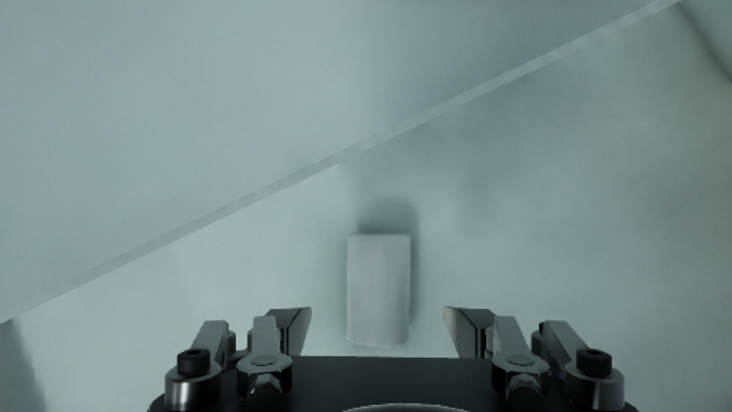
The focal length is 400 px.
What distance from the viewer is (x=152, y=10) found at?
0.483 ft

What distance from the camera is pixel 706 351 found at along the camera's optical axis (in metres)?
0.25

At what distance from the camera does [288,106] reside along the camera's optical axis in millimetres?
142

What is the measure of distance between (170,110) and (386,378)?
4.57 inches

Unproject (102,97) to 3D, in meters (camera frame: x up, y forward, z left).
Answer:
(0.038, 0.143, 0.094)

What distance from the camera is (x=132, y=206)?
138mm

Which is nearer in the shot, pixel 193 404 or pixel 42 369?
pixel 193 404

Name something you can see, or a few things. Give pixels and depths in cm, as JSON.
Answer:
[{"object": "small white cylinder", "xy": [376, 305], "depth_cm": 22.0}]

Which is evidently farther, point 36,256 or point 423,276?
point 423,276

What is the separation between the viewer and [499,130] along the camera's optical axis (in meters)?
0.27

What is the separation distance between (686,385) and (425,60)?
266mm

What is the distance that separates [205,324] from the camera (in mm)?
108

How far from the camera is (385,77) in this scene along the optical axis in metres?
0.14

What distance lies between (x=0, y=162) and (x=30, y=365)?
18.1 centimetres

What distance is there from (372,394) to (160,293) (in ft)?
0.73

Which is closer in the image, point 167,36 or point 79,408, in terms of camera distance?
point 167,36

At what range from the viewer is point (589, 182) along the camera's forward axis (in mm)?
267

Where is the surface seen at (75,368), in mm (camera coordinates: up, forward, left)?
(-102, 252, 182)
